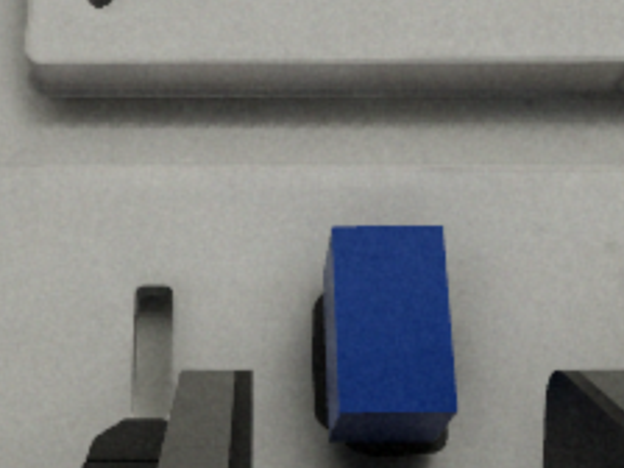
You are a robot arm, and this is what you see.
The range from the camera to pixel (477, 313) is 14cm.
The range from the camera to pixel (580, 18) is 16cm.
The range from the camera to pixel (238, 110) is 16cm.
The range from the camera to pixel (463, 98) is 16cm.
